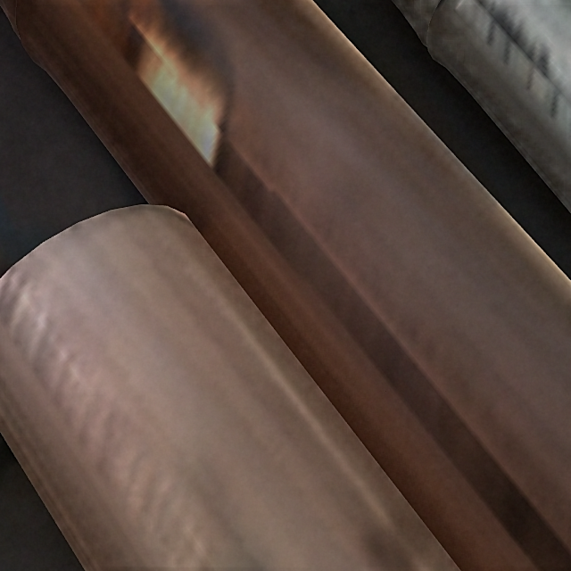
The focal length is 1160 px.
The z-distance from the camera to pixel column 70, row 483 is 28 centimetres.
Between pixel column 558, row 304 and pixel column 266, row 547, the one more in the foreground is pixel column 266, row 547.
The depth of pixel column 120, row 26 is 36 centimetres.
